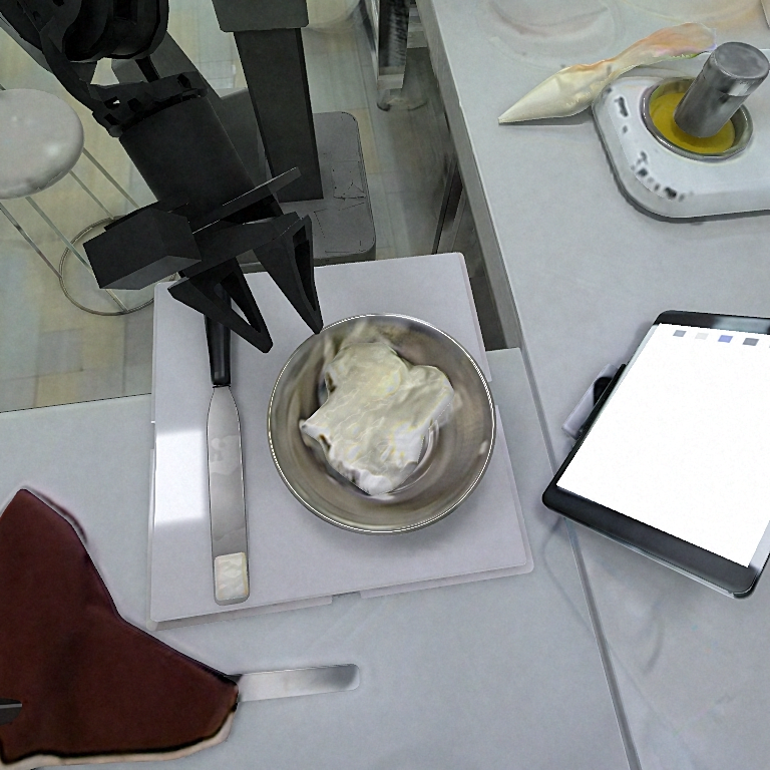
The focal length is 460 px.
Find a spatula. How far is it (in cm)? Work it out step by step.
Pixel: (339, 673)
Edge pixels: (238, 688), (359, 677)
Span in pixels = √((359 − 238)² + (688 − 677)²) = 121 px
Real span ≈ 10.3 cm
Depth = focal length × real span ÷ span in pixels = 460 × 10.3 ÷ 121 = 39.2 cm
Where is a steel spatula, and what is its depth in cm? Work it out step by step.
Pixel: (231, 522)
Edge pixels: (207, 460), (242, 458)
Span in pixels = √((242 − 207)² + (460 − 458)²) = 35 px
Real span ≈ 3.2 cm
Depth = focal length × real span ÷ span in pixels = 460 × 3.2 ÷ 35 = 42.1 cm
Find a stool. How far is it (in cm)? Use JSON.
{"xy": [32, 120], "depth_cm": 100.3}
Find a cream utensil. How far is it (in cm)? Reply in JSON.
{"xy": [553, 92], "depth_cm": 57.4}
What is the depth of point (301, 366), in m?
0.411
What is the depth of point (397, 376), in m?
0.429
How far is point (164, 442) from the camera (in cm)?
44.4
